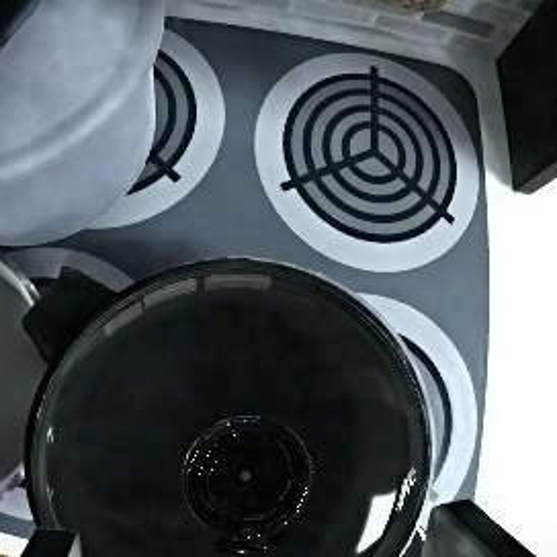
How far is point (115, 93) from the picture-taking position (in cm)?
13.7

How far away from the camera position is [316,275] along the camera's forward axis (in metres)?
0.17

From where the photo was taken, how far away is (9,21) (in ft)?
0.41

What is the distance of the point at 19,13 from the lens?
12.6cm

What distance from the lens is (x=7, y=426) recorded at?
189 millimetres

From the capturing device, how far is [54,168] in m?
0.15

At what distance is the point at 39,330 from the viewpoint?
0.15m

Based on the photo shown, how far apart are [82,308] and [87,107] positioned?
0.201ft

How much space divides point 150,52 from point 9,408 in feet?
0.49

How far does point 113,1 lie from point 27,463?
0.471 feet

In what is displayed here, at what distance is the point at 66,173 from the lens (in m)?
0.15

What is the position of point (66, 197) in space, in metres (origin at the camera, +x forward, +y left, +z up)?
(0.170, 0.073, 0.027)

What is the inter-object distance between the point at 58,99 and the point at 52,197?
4.1 cm

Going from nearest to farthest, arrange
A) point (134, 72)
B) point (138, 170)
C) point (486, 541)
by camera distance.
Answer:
point (486, 541) → point (134, 72) → point (138, 170)

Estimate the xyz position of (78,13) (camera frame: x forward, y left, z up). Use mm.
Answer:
(137, 59, 80)

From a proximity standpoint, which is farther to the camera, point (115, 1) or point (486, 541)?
point (115, 1)

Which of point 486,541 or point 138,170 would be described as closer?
point 486,541

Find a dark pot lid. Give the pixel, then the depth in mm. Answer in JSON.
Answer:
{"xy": [189, 465], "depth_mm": 117}
